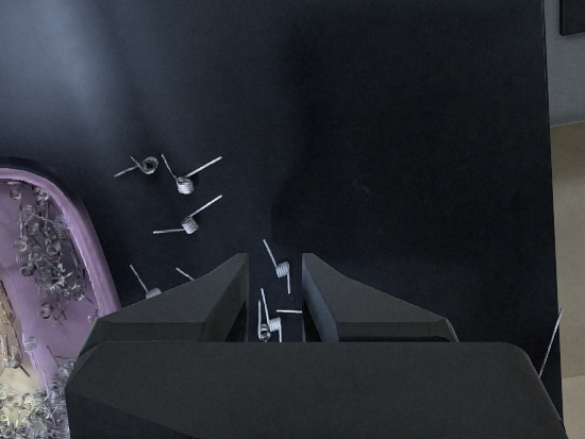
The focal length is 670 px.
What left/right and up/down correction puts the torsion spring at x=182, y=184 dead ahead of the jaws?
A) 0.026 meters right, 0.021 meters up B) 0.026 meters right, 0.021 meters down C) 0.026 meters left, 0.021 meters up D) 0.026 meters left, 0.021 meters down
C)
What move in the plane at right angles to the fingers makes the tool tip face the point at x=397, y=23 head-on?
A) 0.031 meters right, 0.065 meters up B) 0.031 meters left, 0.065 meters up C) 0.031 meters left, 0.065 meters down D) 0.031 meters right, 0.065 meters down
A)
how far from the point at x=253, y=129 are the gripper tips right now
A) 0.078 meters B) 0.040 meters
B)
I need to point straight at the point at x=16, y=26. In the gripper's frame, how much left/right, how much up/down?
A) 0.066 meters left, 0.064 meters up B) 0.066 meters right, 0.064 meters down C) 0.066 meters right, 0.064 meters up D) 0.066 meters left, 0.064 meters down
A)
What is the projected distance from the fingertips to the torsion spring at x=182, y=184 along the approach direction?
0.013 meters
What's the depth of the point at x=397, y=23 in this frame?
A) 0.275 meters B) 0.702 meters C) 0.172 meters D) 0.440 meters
C)
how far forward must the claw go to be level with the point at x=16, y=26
0.016 meters
